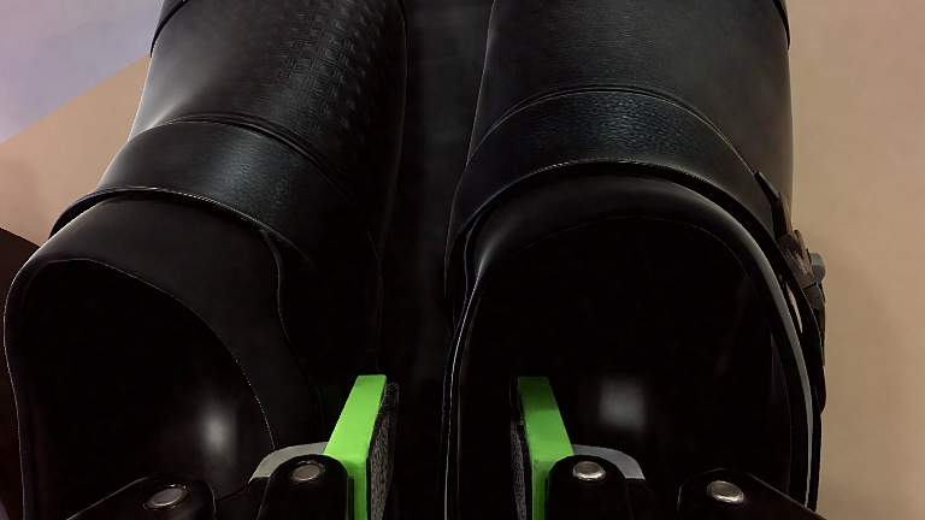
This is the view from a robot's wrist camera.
**Which way, and how far, should the hand shift sideways to be centered on the spot at pixel x=565, y=342?**
right by 3.1 cm

**Which way, and how far, should the hand shift sideways to be centered on the spot at pixel x=571, y=439?**
right by 3.2 cm

**Which way, and how far, should the hand shift sideways to be centered on the spot at pixel x=642, y=396?**
right by 5.1 cm

**Looking down the gripper's axis, how far ahead of the tips is the spot at pixel x=571, y=439?**
2.1 cm

**How far is it, along the gripper's heading, from the fingertips to the spot at pixel x=642, y=396?**
2.4 cm

**wrist cam: the spot at pixel x=571, y=439 above or below the jaws' center line, how far**
down by 1.7 cm

**How much reach is still needed along the approach axis to get level with the spot at pixel x=565, y=342?**
3.0 cm

